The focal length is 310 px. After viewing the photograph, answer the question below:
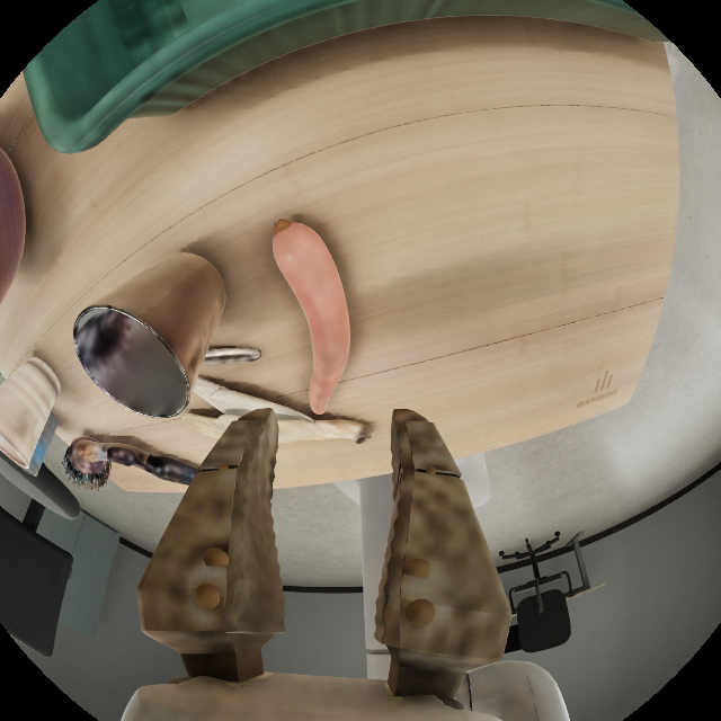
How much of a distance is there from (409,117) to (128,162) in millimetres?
158

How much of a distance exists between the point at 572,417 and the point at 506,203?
23.8 centimetres

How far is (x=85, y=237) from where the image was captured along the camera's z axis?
140 millimetres

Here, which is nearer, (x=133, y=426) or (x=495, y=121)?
(x=495, y=121)

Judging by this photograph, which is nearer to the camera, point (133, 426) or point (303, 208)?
point (303, 208)

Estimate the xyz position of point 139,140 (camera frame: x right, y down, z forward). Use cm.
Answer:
(-12.4, -12.3, 10.8)

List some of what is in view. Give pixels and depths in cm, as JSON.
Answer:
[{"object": "white cup", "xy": [29, 399], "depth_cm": 18.0}, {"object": "banana peel", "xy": [295, 429], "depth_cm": 23.4}, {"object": "dark brush", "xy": [91, 462], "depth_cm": 27.4}, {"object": "curved pinkish food", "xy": [325, 299], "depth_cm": 15.4}]

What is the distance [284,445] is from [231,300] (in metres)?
0.159

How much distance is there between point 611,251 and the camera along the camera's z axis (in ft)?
0.494

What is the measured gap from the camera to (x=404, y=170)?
132mm

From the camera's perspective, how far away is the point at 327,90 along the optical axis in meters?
0.105

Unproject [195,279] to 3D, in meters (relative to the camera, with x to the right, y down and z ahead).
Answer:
(-0.085, -0.042, 0.139)

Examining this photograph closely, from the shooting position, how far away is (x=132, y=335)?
0.148 m

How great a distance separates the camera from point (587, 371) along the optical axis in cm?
22.2

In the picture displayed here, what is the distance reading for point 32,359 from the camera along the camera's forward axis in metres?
0.202

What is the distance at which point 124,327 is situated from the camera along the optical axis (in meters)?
0.142

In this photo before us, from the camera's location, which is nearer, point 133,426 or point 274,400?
point 274,400

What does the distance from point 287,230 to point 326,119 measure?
0.060 meters
